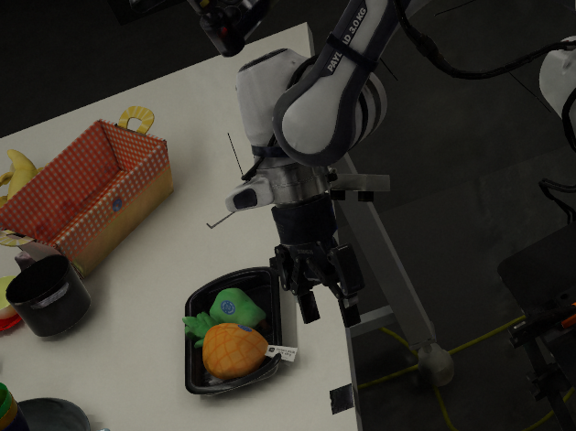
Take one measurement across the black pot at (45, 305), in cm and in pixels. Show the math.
True size ≈ 11.1 cm
Edges: (13, 308), (75, 271)
Size in the image = √((75 - 13)² + (308 - 271)²) = 72 px
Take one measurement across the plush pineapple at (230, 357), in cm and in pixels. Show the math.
True size ≈ 8.2 cm
Edges: (223, 379), (242, 325)
Size in the image = √((242 - 223)² + (379 - 325)²) = 57 px
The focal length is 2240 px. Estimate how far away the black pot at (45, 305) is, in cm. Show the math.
Distance from the camera = focal length × true size / size in the image = 2240 × 11.1 / 72 = 345.3 cm
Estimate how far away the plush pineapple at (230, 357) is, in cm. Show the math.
Distance from the camera = focal length × true size / size in the image = 2240 × 8.2 / 57 = 322.2 cm
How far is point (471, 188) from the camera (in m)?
4.64
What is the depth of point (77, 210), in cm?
369.5
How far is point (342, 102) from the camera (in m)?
2.59
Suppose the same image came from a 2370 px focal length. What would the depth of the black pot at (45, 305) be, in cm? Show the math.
Distance from the camera = focal length × true size / size in the image = 2370 × 11.1 / 72 = 365.4 cm
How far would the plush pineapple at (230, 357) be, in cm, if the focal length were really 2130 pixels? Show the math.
Distance from the camera = focal length × true size / size in the image = 2130 × 8.2 / 57 = 306.4 cm
